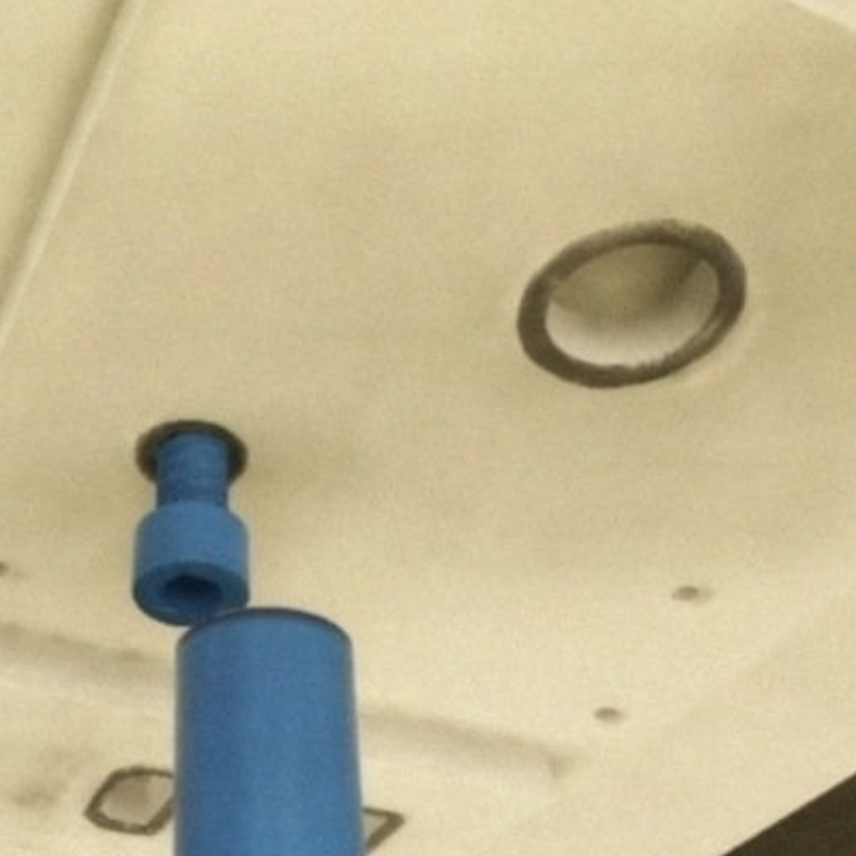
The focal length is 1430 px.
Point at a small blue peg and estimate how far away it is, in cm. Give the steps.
Location: (204, 576)
Edges: (135, 528), (246, 528)
Size in pixels = 246 − 135 = 111 px
Actual size ≈ 1.2 cm
Distance = focal length × actual size / size in pixels = 1430 × 1.2 / 111 = 15.5 cm
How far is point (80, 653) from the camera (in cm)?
20.7
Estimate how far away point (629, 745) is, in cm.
21.2
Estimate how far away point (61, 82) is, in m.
0.131
